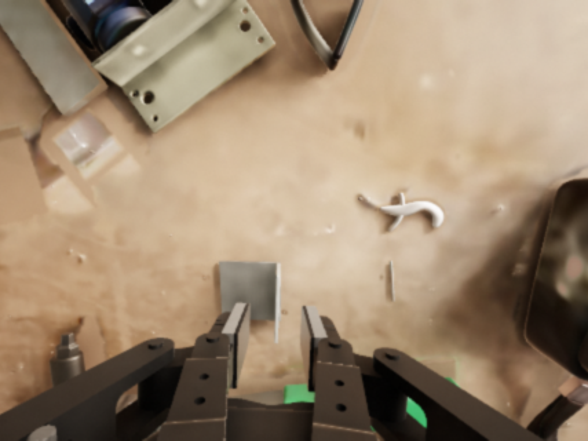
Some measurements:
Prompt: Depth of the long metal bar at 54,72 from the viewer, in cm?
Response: About 17.2 centimeters.

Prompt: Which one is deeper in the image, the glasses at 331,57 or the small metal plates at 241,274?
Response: The small metal plates.

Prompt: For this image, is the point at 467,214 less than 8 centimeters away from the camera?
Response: No.

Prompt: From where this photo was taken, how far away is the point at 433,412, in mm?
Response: About 80 millimeters.

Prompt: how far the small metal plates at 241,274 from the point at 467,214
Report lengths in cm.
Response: About 15.2 centimeters.

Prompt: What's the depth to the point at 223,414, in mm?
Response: About 62 millimeters.

